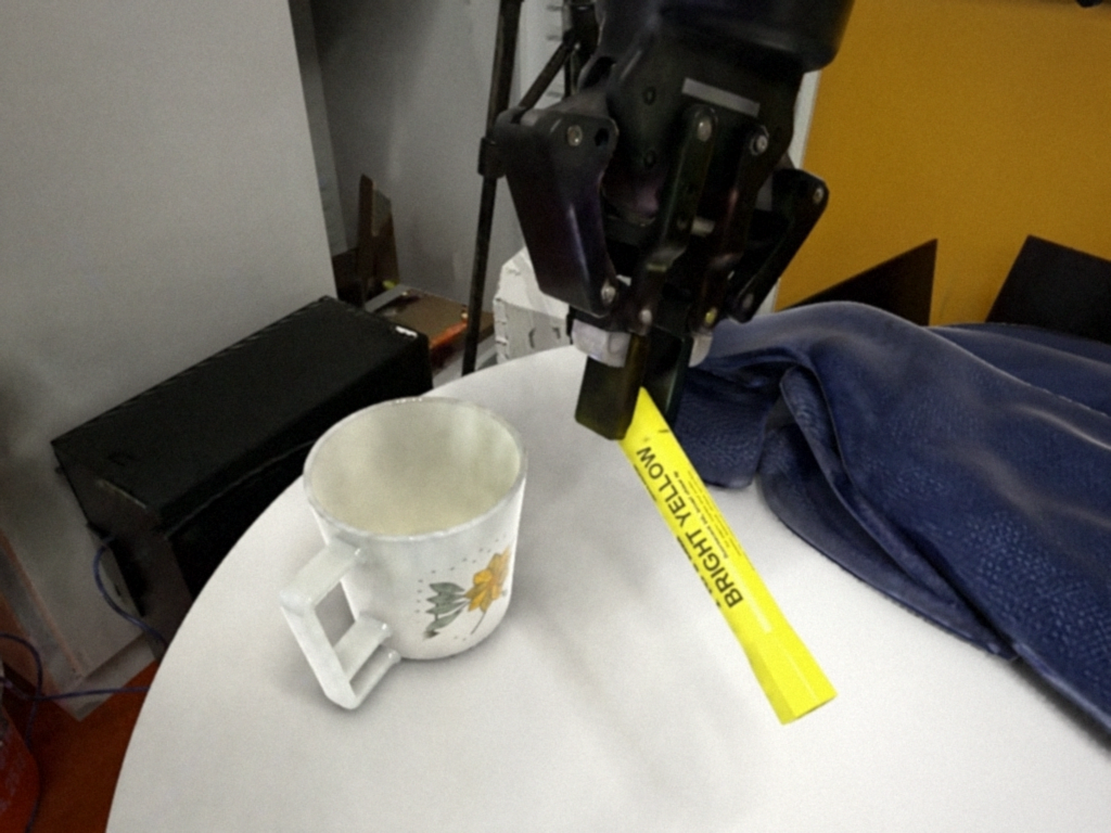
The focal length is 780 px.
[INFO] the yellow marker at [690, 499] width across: 1.7 cm
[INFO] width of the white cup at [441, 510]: 8.5 cm
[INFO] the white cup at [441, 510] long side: 13.0 cm
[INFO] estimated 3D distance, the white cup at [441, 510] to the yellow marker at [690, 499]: 18.5 cm
